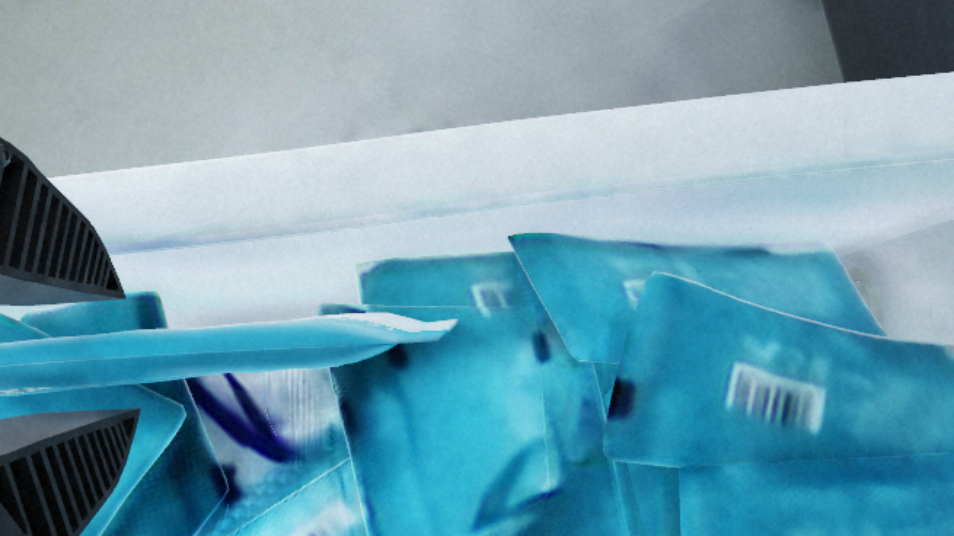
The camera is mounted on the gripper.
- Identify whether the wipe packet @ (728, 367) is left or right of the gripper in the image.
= right
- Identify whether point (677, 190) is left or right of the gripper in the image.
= right
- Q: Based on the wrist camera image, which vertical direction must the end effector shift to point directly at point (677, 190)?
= up
